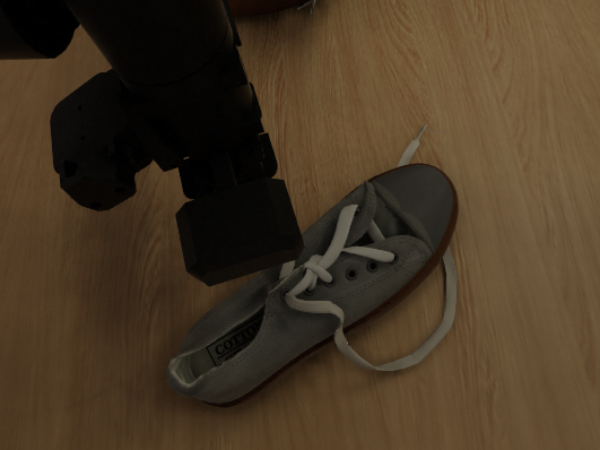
Looking through the camera, point (295, 390) is about 0.34 m away.
The camera is separated from the grey shoe at (380, 215) by 0.34 m.
The segment joining point (585, 420) and the grey shoe at (380, 215) has a length of 0.20 m.
From where the picture was taken, point (229, 37) is about 0.20 m away.
The distance from the camera to point (538, 293) is 0.35 m.
Comparing point (585, 420) and point (157, 200), the more distant object is point (157, 200).
